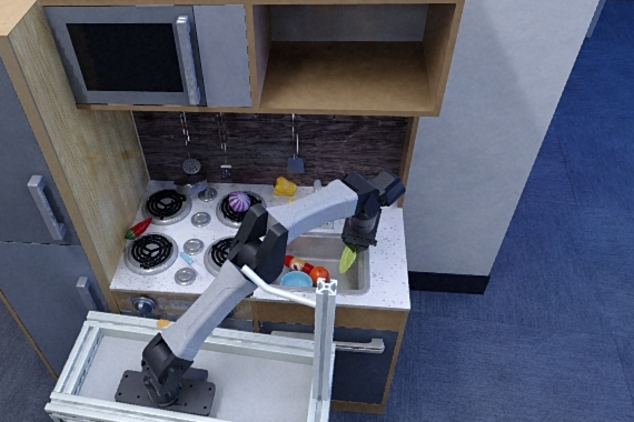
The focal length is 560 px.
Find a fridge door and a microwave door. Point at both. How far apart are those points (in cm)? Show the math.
Fridge door: at (58, 308), depth ≈ 146.1 cm
Microwave door: at (127, 48), depth ≈ 101.3 cm
Gap across the image ≈ 60.9 cm
Depth gap = 146.1 - 101.3 = 44.8 cm
Distance = √(gap across the image² + depth gap²) = √(60.9² + 44.8²) = 75.6 cm
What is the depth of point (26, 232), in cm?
124.2
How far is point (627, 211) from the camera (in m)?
2.146
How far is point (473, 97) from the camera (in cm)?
138.1
